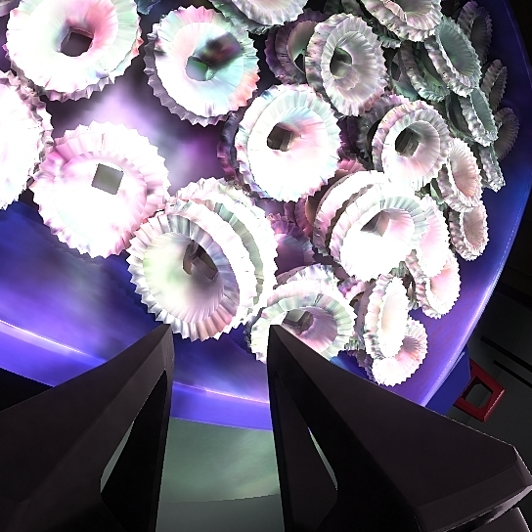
Looking down the gripper's axis, the fingertips are behind the white serrated ring @ (293, 161) by 0.107 meters.
The axial distance from the jaws to the white ruffled ring @ (219, 301) is 0.034 meters.
In the wrist camera frame, the gripper points at the white serrated ring @ (293, 161) by going up.
Distance from the fingertips to the point at (212, 244): 0.038 meters.
The three-part move needed to put the fingertips on the point at (431, 379) is 0.208 meters to the right, 0.152 meters down and 0.106 meters forward.
